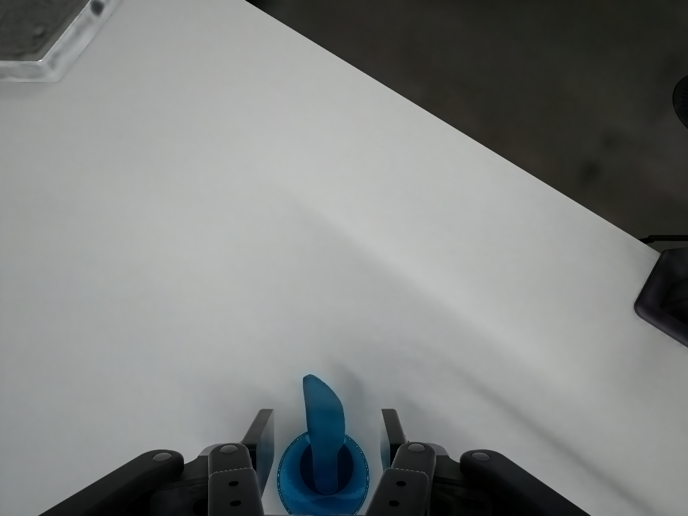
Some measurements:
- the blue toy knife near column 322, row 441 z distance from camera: 209 millimetres
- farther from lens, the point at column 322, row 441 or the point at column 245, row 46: the point at column 245, row 46
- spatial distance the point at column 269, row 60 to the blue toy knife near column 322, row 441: 271 millimetres
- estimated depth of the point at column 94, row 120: 326 millimetres
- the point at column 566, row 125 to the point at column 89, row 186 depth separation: 788 millimetres
